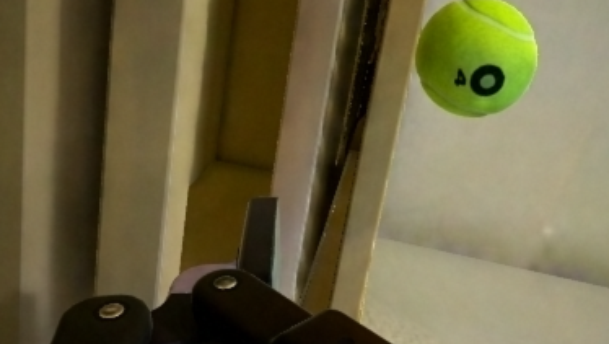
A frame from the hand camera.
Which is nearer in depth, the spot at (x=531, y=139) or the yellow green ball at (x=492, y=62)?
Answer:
yellow green ball at (x=492, y=62)
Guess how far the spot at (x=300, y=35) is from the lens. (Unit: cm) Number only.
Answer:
32.1
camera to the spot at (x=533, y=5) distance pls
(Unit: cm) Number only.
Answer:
83.4
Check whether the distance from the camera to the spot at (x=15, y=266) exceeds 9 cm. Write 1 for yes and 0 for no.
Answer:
1
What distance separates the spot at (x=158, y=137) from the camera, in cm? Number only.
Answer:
18.0
